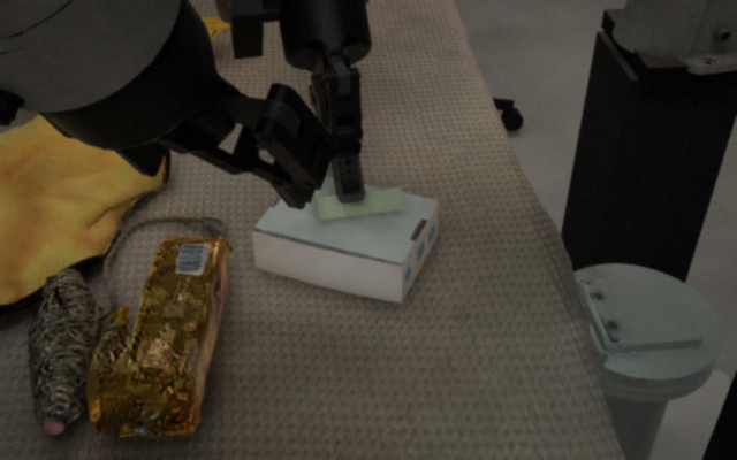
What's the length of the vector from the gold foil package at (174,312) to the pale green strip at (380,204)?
197 millimeters
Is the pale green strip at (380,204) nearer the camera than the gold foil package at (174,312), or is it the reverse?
The gold foil package
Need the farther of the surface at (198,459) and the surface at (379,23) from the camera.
The surface at (379,23)
